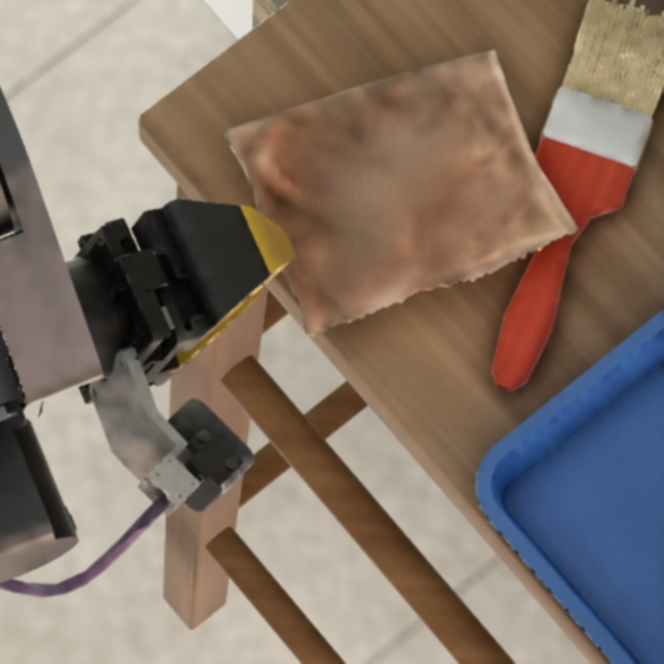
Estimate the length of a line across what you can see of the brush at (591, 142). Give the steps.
Actual size ~ 21.0 cm
Edges: (503, 389), (641, 5)
Size in pixels = sqrt((641 - 503)**2 + (389 - 5)**2) = 408 px
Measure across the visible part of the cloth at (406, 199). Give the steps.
Actual size ~ 10.7 cm
Edges: (366, 83), (436, 286)
Size in pixels = sqrt((436 - 366)**2 + (286 - 83)**2) = 215 px
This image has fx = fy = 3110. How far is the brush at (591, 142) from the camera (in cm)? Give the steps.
Distance from the camera = focal length * actual size / size in pixels = 3110 * 21.0 / 408 = 160.1 cm
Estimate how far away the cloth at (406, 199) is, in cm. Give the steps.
Distance from the camera = focal length * actual size / size in pixels = 3110 * 10.7 / 215 = 154.8 cm
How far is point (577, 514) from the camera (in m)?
1.478
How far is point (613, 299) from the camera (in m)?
1.513
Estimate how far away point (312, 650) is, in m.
2.310
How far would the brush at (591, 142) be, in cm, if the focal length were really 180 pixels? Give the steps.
Distance from the camera = focal length * actual size / size in pixels = 180 * 21.0 / 408 = 9.3 cm
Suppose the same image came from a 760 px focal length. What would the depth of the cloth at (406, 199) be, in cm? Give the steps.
Distance from the camera = focal length * actual size / size in pixels = 760 * 10.7 / 215 = 37.8 cm
